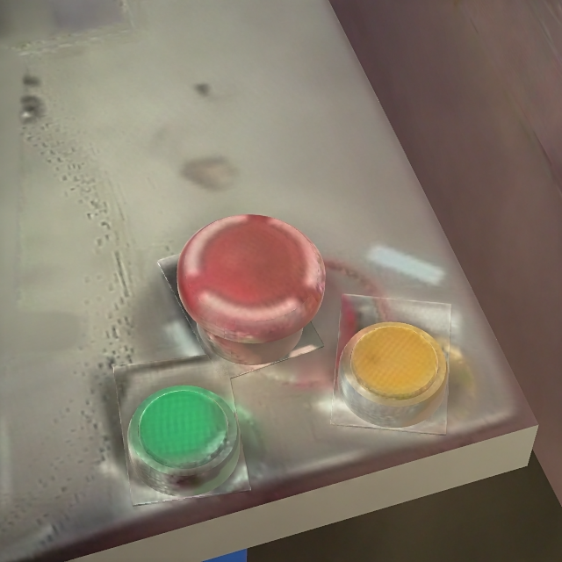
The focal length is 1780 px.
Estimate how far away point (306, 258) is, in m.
0.476
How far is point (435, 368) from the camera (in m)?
0.475
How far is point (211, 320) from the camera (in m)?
0.467
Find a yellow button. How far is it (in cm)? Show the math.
Pixel: (401, 377)
Edges: (350, 363), (438, 363)
Apparent span = 438 - 350 = 88 px
Physical span ~ 2.3 cm
Distance = focal length * physical span / apparent span = 1780 * 2.3 / 88 = 46.5 cm
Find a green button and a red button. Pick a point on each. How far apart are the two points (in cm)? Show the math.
Green button: pixel (195, 417), depth ~ 46.3 cm
Red button: pixel (272, 264), depth ~ 47.4 cm
Difference across the image ~ 4.5 cm
Depth difference = 47.4 - 46.3 = 1.1 cm
Total distance = sqrt(difference across the image**2 + depth difference**2) = sqrt(4.5**2 + 1.1**2) = 4.6 cm
